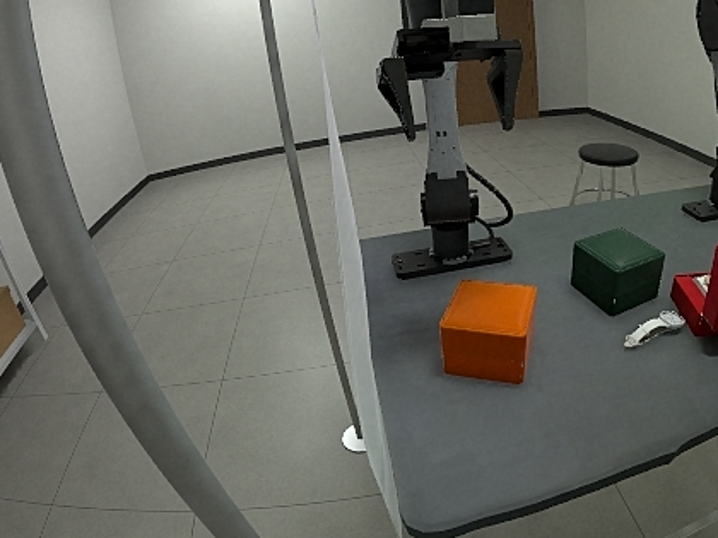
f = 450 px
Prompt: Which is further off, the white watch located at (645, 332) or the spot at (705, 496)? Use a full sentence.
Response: Looking at the white watch located at (645, 332) and the spot at (705, 496), the one further back is the spot at (705, 496).

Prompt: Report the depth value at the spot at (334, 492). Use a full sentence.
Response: Measured from the camera, the spot at (334, 492) is 1.201 m away.

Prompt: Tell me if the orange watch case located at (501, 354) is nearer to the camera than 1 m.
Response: yes

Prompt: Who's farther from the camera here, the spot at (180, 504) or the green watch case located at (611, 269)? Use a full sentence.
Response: Between the spot at (180, 504) and the green watch case located at (611, 269), the more distant from the lens is the spot at (180, 504).

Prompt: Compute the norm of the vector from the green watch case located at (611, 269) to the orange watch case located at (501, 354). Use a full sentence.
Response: The distance separating the green watch case located at (611, 269) and the orange watch case located at (501, 354) is roughly 0.201 m.

